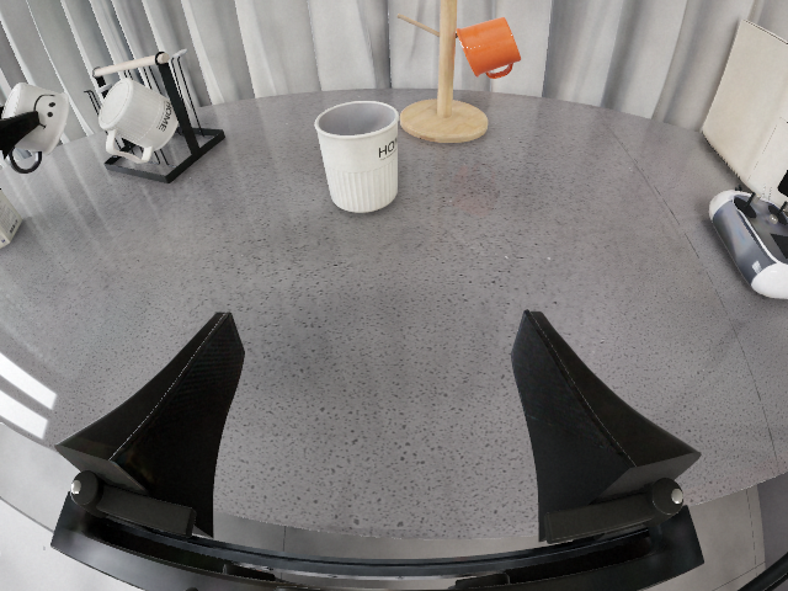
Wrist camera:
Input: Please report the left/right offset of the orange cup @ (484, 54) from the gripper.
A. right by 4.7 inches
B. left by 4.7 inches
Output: A
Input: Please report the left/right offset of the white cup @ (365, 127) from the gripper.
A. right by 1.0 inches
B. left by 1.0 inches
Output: B
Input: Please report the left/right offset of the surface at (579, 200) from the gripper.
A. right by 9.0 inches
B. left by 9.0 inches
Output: A
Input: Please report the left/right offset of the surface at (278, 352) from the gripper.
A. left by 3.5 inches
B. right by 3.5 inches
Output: A
